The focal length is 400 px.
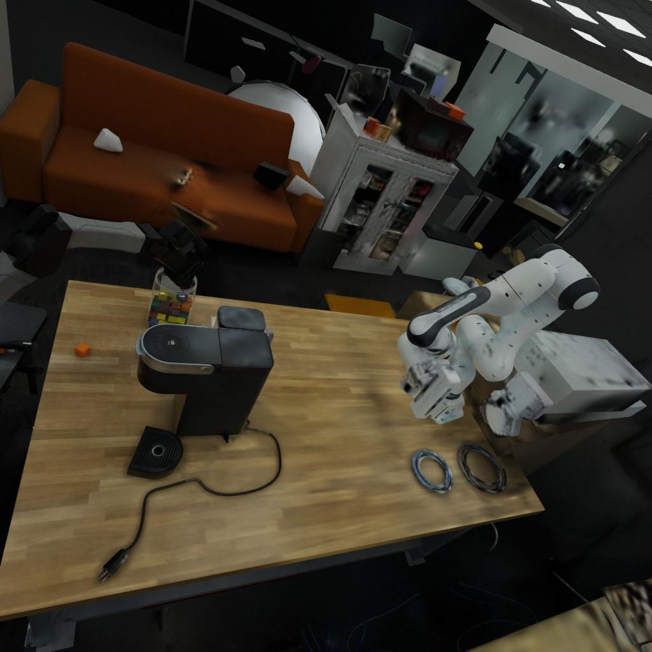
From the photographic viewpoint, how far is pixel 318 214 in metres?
2.84

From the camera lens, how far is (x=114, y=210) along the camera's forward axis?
2353mm

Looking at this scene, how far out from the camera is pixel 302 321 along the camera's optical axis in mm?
1587

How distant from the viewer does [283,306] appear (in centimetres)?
160.5

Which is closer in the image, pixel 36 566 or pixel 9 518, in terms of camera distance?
pixel 36 566

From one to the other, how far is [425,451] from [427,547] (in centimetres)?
71.3

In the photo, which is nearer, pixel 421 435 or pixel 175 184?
pixel 421 435

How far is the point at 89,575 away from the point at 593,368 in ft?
5.70

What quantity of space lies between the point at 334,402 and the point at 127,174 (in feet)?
6.42

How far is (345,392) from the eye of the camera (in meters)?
1.41

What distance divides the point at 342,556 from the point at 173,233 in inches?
55.06

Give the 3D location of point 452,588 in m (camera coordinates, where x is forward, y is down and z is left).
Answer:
(1.847, 1.217, -0.587)

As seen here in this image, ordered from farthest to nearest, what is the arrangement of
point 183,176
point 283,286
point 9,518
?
point 283,286, point 183,176, point 9,518

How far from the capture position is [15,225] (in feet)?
7.63

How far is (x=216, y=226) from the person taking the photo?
8.571 feet

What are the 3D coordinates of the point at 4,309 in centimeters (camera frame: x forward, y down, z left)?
(110.6, -4.7, 89.4)

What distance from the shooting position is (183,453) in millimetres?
1001
